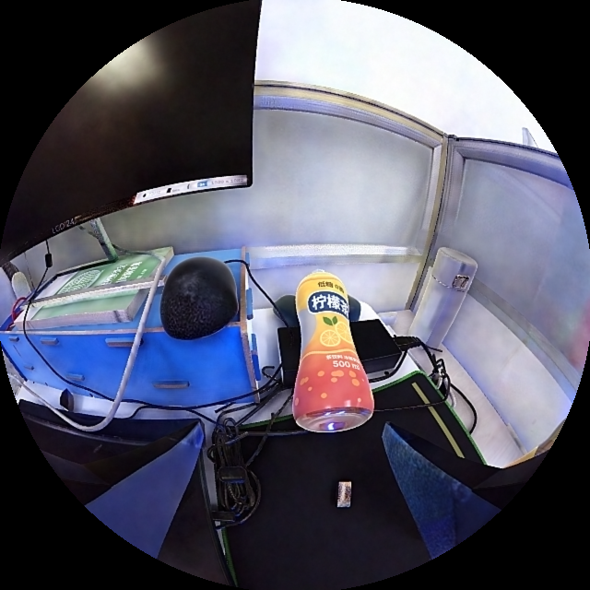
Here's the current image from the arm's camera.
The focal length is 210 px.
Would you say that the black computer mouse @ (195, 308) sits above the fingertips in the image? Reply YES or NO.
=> YES.
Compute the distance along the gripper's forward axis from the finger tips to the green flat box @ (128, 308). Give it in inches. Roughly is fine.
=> 3 inches.
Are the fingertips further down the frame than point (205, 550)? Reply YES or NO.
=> NO.
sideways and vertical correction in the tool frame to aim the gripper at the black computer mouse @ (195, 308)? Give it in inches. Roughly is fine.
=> Left by 3 inches / up by 2 inches.
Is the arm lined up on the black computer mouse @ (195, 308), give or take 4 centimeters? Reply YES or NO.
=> NO.
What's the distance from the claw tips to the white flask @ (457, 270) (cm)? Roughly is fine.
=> 35 centimeters.
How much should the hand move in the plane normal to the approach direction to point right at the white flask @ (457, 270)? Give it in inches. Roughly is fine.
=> Right by 11 inches / up by 4 inches.
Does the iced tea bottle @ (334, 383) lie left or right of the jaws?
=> Right.
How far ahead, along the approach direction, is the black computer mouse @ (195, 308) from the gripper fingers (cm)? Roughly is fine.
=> 6 centimeters.
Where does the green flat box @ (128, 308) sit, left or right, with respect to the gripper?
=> Left.
